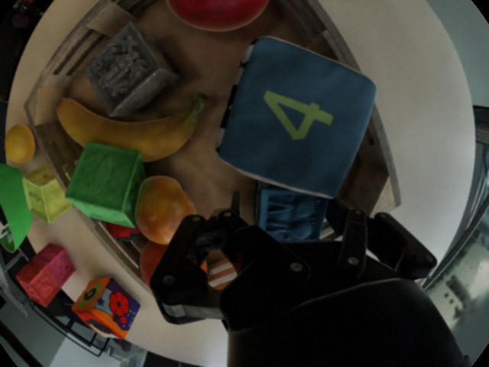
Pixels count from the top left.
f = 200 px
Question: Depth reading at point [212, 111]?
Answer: 171 mm

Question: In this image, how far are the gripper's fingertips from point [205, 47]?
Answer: 152 mm

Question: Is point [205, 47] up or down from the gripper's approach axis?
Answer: up

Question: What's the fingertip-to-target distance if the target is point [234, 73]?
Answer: 117 mm

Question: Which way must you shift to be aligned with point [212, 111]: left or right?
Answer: left

